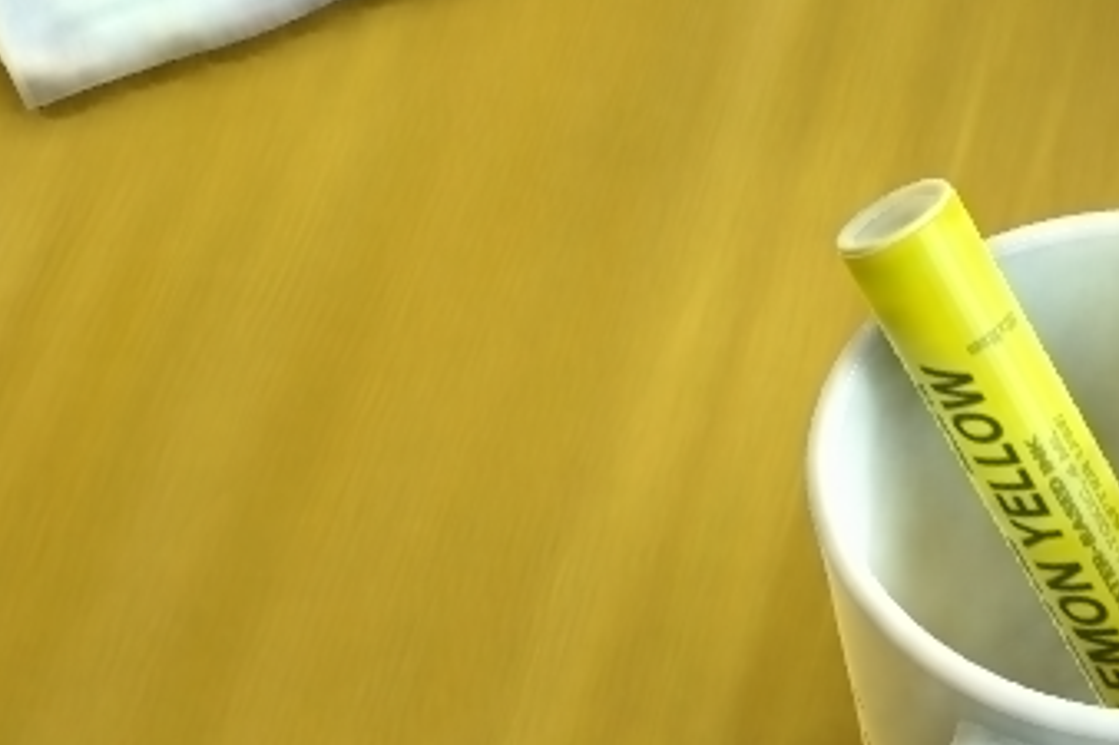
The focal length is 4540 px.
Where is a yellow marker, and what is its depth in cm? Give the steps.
Position in the image: (938, 299)
Endpoints: (982, 496), (1092, 433)
Span in pixels = sqrt((1092 - 982)^2 + (496 - 433)^2) = 127 px
True span: about 1.8 cm
Depth = focal length * true span / span in pixels = 4540 * 1.8 / 127 = 64.3 cm
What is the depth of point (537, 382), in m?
0.76
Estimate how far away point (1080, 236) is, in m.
0.65
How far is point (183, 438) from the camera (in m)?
0.75
